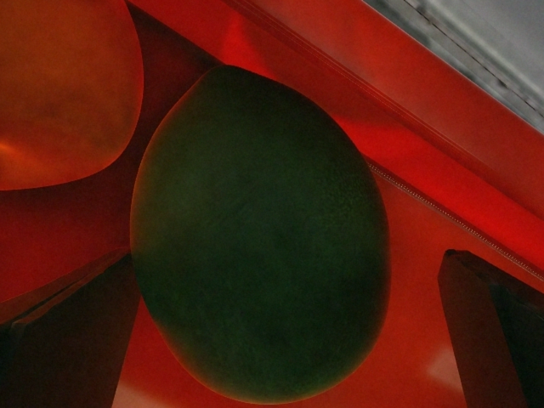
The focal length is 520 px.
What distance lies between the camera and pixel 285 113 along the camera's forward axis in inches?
4.52

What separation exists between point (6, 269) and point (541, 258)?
0.170m

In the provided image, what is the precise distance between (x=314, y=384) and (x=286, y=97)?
0.220 ft

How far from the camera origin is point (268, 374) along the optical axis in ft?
0.385

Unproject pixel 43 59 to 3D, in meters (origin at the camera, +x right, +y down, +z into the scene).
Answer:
(-0.039, -0.025, 0.090)

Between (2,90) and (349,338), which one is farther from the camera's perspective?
(349,338)

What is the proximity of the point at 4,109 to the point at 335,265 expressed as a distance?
0.229ft

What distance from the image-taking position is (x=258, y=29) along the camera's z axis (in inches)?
3.63

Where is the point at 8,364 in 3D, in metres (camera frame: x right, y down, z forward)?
(-0.043, 0.026, 0.085)

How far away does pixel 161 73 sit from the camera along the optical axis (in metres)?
0.159

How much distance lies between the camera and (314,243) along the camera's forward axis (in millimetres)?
109

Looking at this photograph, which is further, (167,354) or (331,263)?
(167,354)

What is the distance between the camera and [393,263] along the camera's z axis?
18.5 cm

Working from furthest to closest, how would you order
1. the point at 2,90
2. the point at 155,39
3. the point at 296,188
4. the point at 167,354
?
the point at 167,354
the point at 155,39
the point at 296,188
the point at 2,90

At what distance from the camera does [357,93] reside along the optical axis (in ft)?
0.313

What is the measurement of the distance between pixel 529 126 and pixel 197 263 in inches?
2.81

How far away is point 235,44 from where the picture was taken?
11.9 centimetres

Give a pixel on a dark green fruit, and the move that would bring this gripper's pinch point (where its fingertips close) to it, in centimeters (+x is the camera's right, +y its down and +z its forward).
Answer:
[289,206], offset (-0.2, -1.1, -3.4)
